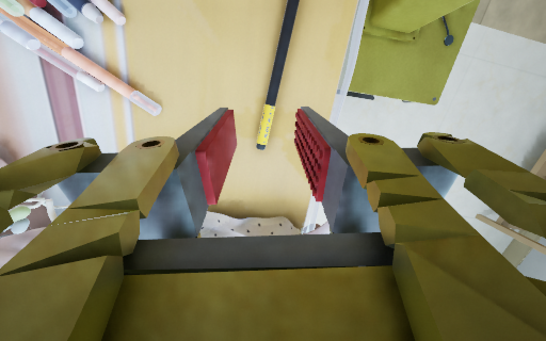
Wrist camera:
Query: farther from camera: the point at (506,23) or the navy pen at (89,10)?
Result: The farther one is the point at (506,23).
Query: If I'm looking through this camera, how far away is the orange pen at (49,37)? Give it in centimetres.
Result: The depth is 13.6 centimetres.
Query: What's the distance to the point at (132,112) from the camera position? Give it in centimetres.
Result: Estimated at 16.4 centimetres.
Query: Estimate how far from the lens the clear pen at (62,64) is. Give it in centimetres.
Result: Close to 14.1 centimetres.
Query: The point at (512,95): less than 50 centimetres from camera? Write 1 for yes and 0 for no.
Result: 0
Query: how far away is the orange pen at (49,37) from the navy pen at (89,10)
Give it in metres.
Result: roughly 0.039 metres
